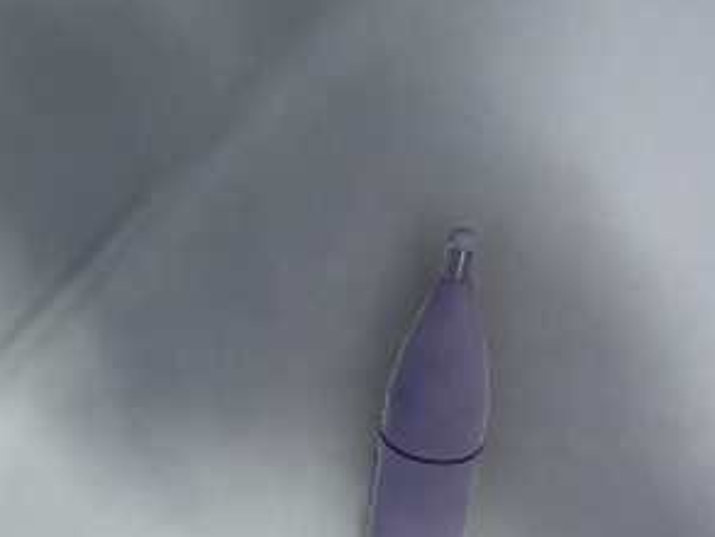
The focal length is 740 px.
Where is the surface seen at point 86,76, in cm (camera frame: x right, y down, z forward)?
(-5.1, -3.5, 15.2)

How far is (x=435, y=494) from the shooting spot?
0.480ft

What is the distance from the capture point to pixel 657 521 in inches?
6.63

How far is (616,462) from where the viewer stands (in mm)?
165

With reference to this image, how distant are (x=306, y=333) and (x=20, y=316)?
0.208ft

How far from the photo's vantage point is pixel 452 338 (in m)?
0.141

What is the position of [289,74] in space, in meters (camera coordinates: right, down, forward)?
(-0.013, -0.035, 0.148)

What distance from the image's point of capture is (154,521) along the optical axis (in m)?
0.180

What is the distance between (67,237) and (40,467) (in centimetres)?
5.9

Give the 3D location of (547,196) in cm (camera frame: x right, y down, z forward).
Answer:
(3.8, -1.3, 15.0)

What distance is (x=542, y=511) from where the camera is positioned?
17.0cm

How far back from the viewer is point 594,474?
166 mm

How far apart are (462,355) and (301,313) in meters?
0.039

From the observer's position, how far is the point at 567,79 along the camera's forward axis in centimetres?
14.4

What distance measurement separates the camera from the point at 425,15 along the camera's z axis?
0.143 m
